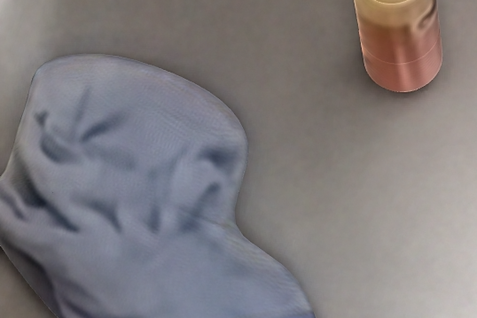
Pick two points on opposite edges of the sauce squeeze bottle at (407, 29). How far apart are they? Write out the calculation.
Real size ≈ 4.1 cm
Edge pixels: (360, 35), (439, 26)
Size in the image = sqrt((439 - 360)^2 + (35 - 26)^2) = 80 px
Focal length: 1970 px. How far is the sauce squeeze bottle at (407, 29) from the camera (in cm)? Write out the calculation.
Depth = focal length * real size / size in the image = 1970 * 4.1 / 80 = 101.0 cm
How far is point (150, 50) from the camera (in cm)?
107.8
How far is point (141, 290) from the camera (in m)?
0.976
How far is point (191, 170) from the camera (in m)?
1.008
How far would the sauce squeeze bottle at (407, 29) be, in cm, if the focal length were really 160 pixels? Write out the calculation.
Depth = focal length * real size / size in the image = 160 * 4.1 / 80 = 8.2 cm
